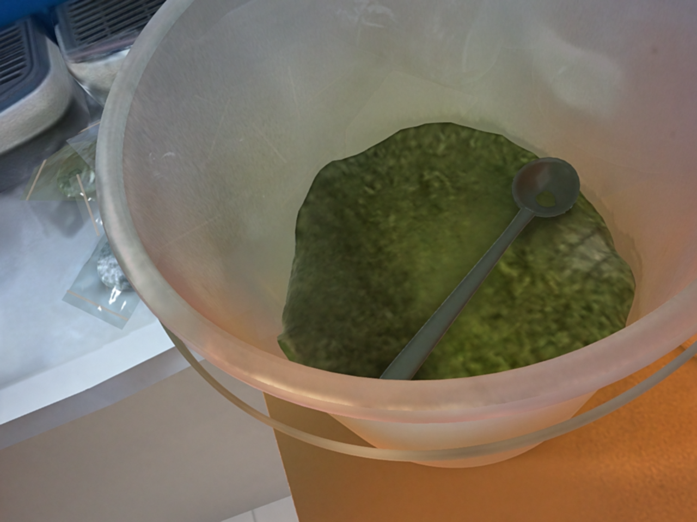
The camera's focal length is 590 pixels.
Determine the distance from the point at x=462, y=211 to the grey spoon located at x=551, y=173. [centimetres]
6.2 cm
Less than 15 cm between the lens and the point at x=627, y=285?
no
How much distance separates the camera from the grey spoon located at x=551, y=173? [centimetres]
37.4 cm
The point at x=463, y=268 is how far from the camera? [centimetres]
34.5 cm
